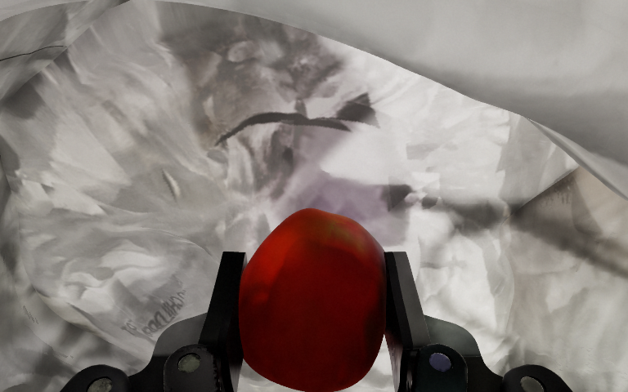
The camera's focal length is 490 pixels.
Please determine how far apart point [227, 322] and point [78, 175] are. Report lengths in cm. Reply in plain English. Point [227, 322] and point [78, 175] are 8.3 cm apart.
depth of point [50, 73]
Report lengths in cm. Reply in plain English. From where the picture was taken, point [50, 73] is about 14.6 cm away.
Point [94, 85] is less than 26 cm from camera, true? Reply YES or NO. YES
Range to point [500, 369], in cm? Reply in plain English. The camera is separated from point [500, 369] by 22.7 cm.
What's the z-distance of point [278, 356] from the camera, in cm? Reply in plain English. In camera coordinates, point [278, 356] has a depth of 12.6 cm.
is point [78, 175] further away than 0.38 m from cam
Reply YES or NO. NO
